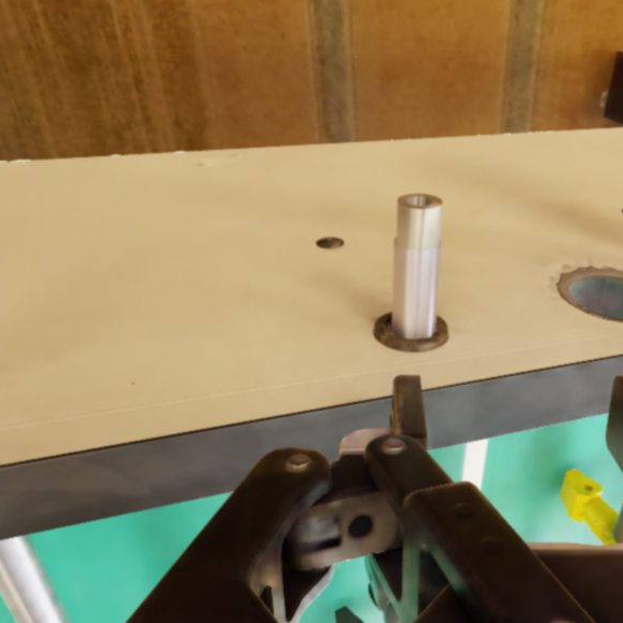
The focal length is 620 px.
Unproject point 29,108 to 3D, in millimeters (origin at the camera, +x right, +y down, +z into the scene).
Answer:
(-370, -266, 933)

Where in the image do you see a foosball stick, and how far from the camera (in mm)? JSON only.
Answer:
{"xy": [415, 243], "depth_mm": 197}

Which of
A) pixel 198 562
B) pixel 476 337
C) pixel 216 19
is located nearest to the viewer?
pixel 198 562

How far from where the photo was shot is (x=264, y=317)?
9.31 inches

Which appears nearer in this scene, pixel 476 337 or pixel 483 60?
pixel 476 337

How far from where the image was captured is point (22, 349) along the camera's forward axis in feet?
0.73

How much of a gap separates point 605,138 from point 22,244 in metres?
0.40

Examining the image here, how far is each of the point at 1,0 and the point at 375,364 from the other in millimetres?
870

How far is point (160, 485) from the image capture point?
18.6cm

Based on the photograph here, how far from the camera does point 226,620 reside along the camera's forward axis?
0.261 feet

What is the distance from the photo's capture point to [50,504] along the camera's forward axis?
7.14 inches

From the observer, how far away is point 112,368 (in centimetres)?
21.1

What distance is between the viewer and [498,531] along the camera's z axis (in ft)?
0.28

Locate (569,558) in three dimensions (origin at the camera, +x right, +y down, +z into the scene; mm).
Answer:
(40, 38, 88)

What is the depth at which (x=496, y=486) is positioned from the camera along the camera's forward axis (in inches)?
15.21

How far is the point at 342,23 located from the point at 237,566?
97.4cm

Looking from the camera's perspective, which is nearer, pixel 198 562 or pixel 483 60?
pixel 198 562

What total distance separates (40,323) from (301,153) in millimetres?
236
